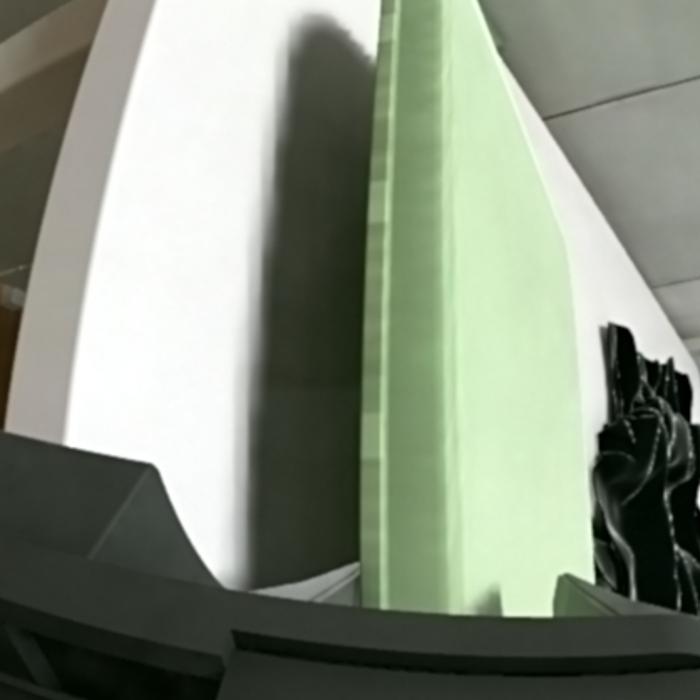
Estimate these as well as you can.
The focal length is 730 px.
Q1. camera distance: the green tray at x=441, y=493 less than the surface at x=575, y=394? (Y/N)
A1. Y

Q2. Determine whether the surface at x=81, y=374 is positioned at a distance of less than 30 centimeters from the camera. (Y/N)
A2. Y

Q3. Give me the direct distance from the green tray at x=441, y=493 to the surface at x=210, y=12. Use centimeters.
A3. ~13.3 centimeters

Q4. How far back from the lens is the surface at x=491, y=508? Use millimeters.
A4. ~168 millimeters

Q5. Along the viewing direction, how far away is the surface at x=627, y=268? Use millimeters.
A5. ~667 millimeters

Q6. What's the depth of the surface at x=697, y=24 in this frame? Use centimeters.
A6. ~38.4 centimeters

